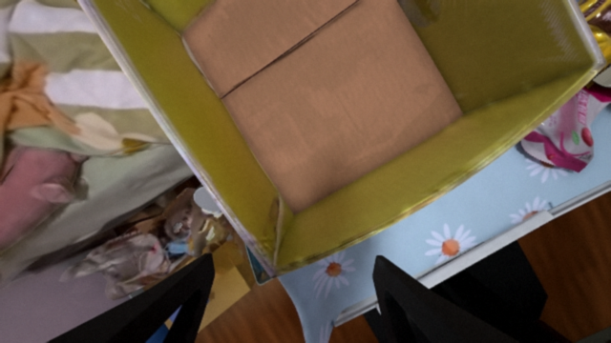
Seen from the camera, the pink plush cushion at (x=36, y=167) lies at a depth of 441mm.
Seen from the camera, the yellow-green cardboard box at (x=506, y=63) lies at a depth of 177mm.
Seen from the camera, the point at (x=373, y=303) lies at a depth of 280mm.
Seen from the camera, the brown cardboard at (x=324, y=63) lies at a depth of 253mm.
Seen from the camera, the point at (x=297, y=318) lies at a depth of 1088mm.
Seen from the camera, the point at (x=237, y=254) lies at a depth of 1016mm.
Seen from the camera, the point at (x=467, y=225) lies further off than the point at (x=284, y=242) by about 83mm.
